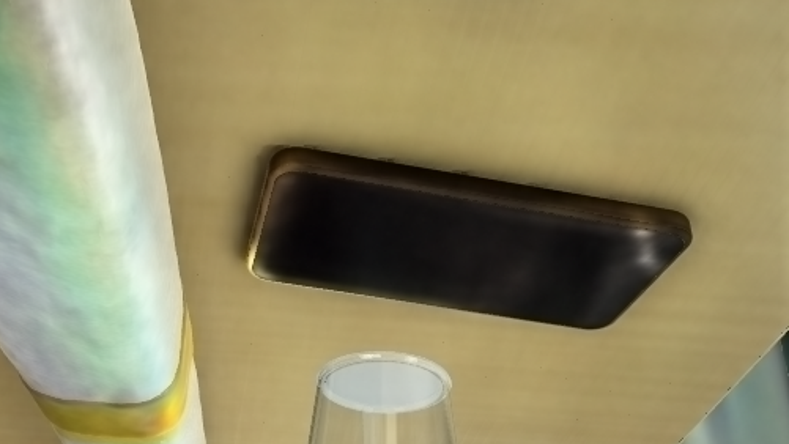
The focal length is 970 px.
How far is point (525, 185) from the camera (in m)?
0.33
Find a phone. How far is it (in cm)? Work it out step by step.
Location: (574, 243)
Opposite edges: (256, 209), (658, 277)
Apparent span = √((658 − 256)² + (277 − 209)²) = 408 px
True span ≈ 14.9 cm
Distance = focal length × true span / apparent span = 970 × 14.9 / 408 = 35.4 cm
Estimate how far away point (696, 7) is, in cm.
25.9
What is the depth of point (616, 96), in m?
0.29
